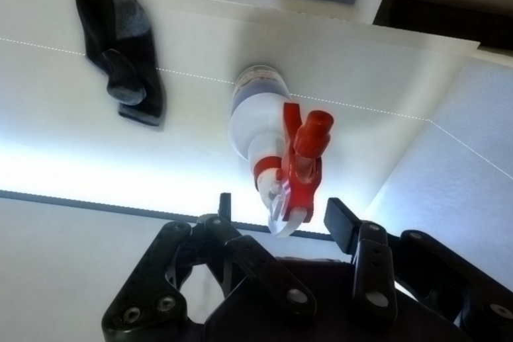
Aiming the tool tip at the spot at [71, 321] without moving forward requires 11.0 inches left and 9.5 inches down.
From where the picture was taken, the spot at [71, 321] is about 13.6 inches away.
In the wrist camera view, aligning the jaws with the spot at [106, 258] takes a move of 10.7 inches left and 8.3 inches down.
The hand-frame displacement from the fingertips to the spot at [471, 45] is 12.5 inches right, 5.4 inches up and 9.4 inches forward.
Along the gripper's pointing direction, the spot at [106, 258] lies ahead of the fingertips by 7.5 inches.
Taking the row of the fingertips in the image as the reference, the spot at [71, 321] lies below it.
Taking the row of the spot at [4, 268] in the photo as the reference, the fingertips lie above it.
